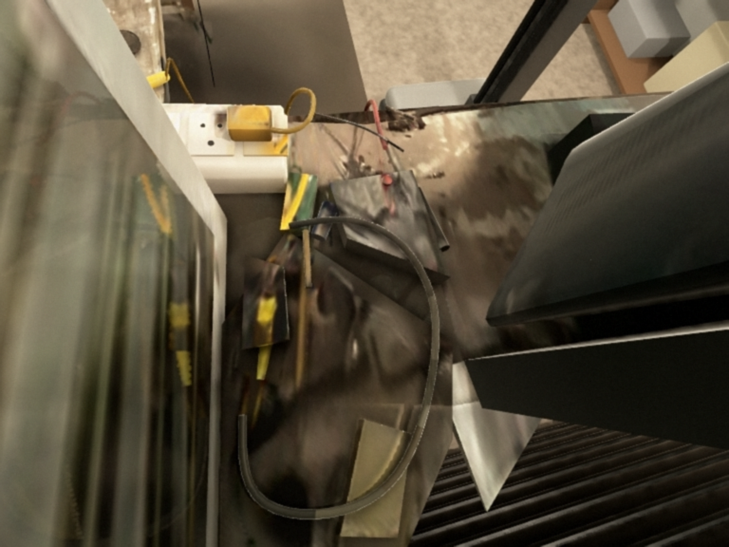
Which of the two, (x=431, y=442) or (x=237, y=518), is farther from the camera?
(x=431, y=442)

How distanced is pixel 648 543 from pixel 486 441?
1.446ft

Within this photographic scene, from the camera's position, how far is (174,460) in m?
0.208

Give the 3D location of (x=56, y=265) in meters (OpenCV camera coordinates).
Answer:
(-0.100, -0.003, 0.118)

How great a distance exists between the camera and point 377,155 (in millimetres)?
432

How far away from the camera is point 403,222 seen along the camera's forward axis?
374 mm

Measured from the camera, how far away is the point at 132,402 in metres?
0.163

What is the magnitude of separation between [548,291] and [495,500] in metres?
0.752

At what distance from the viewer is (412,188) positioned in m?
0.385

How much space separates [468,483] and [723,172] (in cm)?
95.6

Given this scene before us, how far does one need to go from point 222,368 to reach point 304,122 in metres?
0.254

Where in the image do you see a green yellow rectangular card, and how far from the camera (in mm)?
(303, 195), 381 mm

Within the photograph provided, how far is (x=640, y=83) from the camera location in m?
1.831

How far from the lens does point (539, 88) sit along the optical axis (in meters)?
1.821

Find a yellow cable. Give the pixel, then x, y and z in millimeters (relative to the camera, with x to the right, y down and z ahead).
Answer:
(304, 125), at (-62, -152, 373)

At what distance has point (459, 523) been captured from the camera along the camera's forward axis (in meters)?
0.742

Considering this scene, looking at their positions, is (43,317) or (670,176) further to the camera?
(670,176)

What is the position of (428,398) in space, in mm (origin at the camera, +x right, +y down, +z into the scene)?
(58, 113, 330)

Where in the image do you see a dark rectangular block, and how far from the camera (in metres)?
[267,308], 0.342 metres

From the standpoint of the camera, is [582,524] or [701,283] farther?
[582,524]
